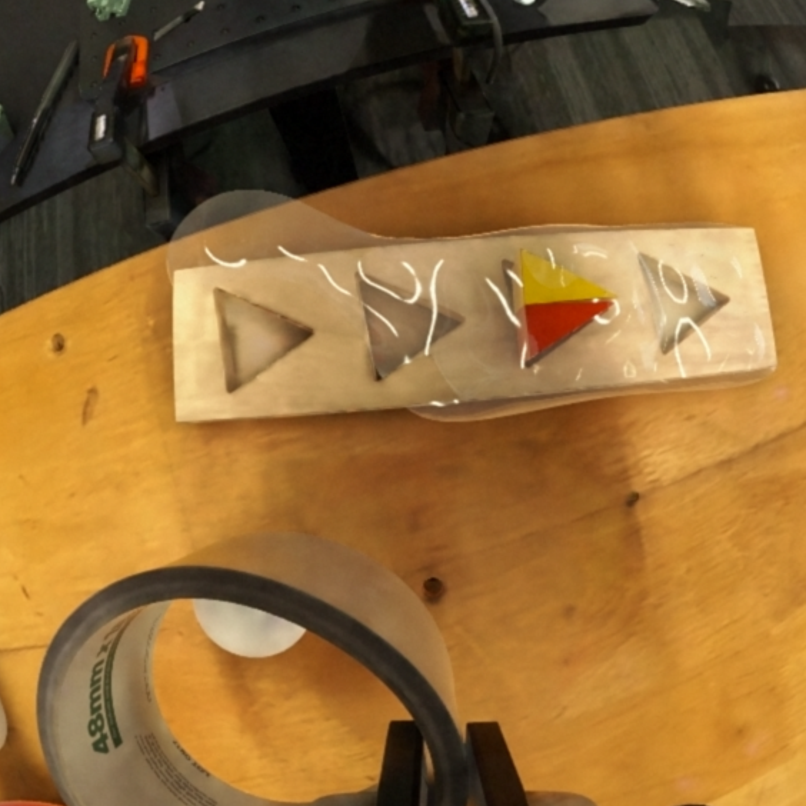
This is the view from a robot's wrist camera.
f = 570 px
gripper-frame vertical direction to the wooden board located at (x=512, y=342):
up
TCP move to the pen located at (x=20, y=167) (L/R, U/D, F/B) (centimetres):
29.2 to the left, 24.6 up, 18.8 forward
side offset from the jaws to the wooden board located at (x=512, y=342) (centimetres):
2.2 to the right
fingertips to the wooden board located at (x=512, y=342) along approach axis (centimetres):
5.6
